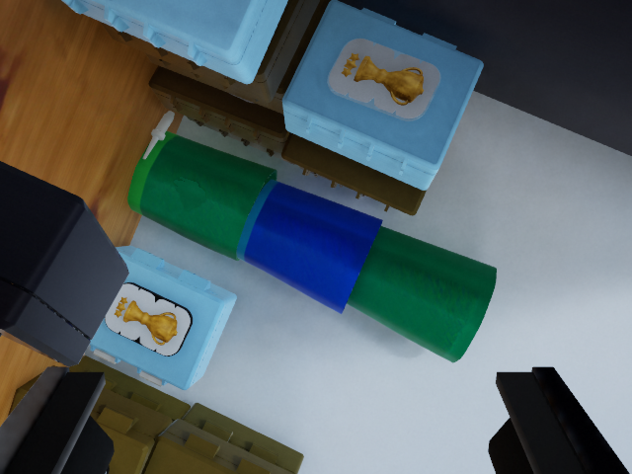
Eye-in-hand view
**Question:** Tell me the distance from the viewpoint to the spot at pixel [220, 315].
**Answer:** 626 millimeters

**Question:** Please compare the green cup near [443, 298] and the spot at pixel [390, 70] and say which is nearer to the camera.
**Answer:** the spot at pixel [390, 70]

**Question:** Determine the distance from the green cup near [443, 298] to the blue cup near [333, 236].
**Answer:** 107 millimeters

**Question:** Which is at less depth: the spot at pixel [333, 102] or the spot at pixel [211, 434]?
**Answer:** the spot at pixel [333, 102]

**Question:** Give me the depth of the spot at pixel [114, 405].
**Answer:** 600 millimeters

